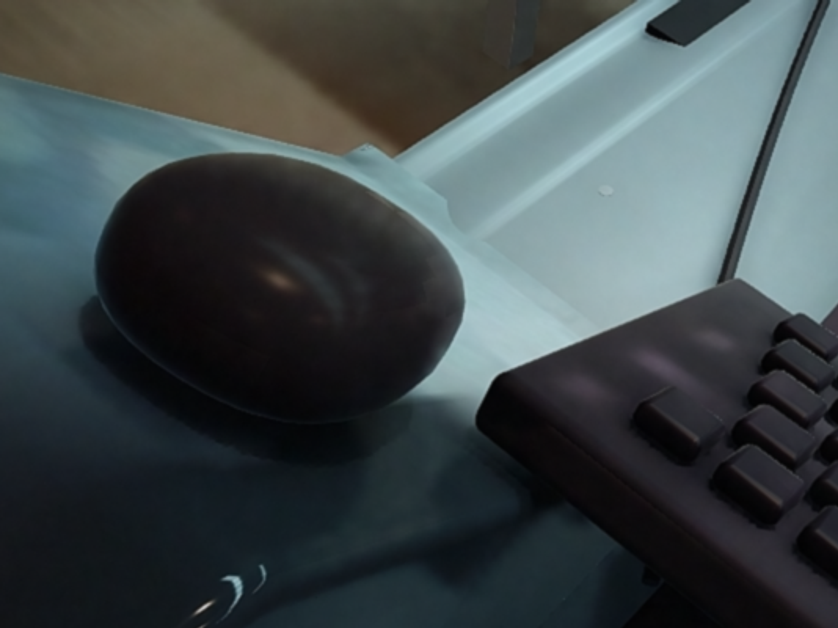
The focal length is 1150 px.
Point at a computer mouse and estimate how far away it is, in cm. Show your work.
Location: (259, 245)
Edges: (114, 204), (437, 365)
Span in the image = sqrt((437 - 114)^2 + (365 - 204)^2) = 361 px
Physical span ≈ 5.2 cm
Distance = focal length * physical span / span in the image = 1150 * 5.2 / 361 = 16.6 cm
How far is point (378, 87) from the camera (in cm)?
150.4
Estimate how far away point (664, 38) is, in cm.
44.7
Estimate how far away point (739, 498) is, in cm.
21.0
